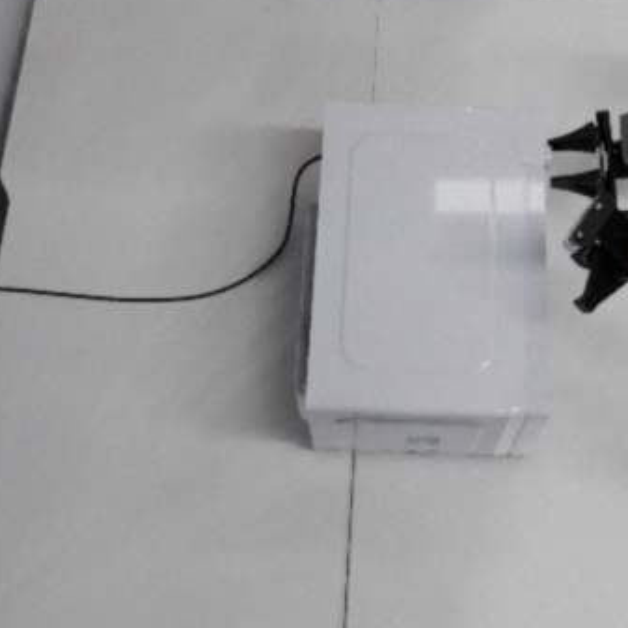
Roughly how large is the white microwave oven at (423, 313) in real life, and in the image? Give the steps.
True size ≈ 48.6 cm
Edges: (420, 452), (428, 104)
Apparent size = √((428 − 420)² + (452 − 104)²) = 348 px
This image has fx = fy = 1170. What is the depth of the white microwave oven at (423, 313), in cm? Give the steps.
Distance from the camera = focal length × true size ÷ apparent size = 1170 × 48.6 ÷ 348 = 163.4 cm
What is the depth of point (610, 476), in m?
1.704
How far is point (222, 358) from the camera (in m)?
1.766
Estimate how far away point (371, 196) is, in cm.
160.2
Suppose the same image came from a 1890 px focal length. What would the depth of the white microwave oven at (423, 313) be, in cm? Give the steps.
Distance from the camera = focal length × true size ÷ apparent size = 1890 × 48.6 ÷ 348 = 263.9 cm
